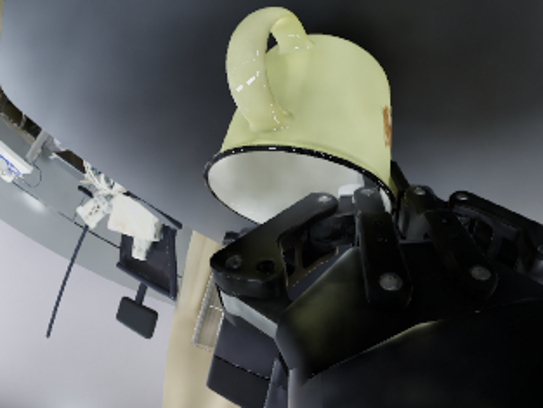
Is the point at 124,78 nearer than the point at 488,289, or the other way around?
the point at 488,289

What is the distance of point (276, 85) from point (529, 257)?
12.4 cm

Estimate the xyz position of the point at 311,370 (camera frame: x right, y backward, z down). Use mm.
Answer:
(7, -59, 35)

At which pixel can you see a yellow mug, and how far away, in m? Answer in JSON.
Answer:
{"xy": [339, 117], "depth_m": 0.121}

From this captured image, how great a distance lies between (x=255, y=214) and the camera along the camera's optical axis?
0.19 m

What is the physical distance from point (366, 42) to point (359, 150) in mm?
84

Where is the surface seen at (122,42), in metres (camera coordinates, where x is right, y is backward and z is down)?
(-0.131, -0.216, -0.127)

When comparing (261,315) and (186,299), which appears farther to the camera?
(186,299)

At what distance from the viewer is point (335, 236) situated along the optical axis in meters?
0.12

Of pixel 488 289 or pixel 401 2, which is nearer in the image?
pixel 488 289

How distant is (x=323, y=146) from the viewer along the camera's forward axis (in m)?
0.12

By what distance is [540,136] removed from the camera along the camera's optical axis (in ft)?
0.55

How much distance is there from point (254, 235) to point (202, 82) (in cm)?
17.8

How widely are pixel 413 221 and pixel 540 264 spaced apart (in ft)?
0.17

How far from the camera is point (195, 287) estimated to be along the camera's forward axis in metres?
0.88

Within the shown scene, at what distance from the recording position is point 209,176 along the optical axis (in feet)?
0.49

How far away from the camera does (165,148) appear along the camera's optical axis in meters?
0.37

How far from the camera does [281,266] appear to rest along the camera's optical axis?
89mm
